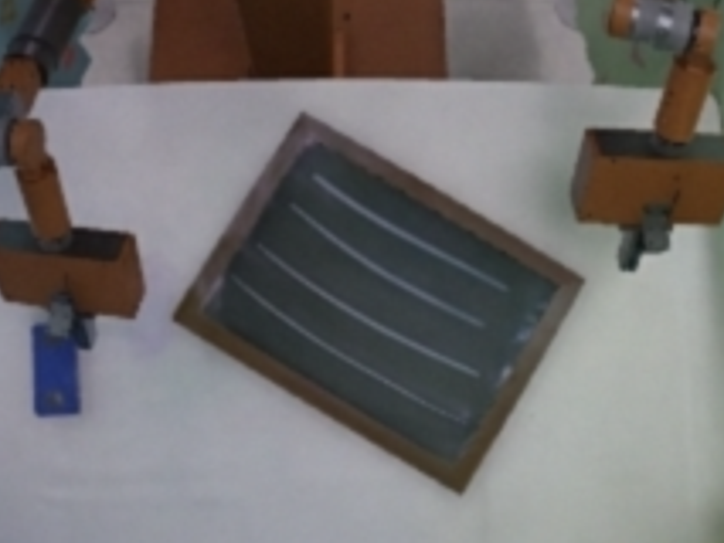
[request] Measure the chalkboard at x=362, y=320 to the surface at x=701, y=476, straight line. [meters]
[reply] 0.468
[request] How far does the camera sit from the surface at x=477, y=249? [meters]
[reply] 1.031
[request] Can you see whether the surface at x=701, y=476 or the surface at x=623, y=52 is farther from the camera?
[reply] surface at x=623, y=52
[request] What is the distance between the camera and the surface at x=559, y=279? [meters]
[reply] 1.024
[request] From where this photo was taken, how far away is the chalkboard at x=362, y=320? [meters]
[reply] 1.014
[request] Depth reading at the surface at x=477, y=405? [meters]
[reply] 1.001
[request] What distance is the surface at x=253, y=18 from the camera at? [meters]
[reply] 1.212
